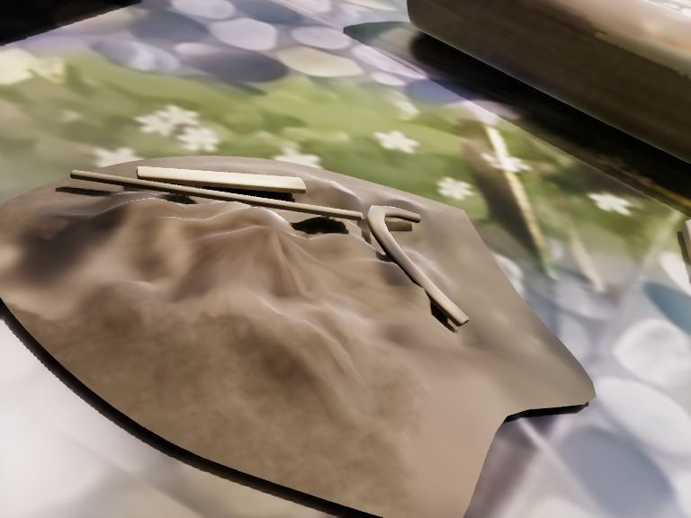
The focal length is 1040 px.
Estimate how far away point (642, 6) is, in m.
0.595
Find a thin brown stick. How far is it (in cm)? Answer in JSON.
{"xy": [133, 183], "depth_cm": 40.4}
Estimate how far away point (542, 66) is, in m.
0.615
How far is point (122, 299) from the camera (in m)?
0.344
